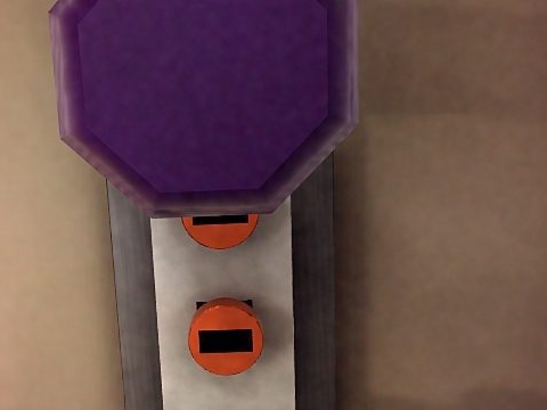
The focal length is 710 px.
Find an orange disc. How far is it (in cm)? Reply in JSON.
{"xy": [225, 353], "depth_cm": 16.0}
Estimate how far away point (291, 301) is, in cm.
16.5
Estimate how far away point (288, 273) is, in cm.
16.4
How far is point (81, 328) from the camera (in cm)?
19.3
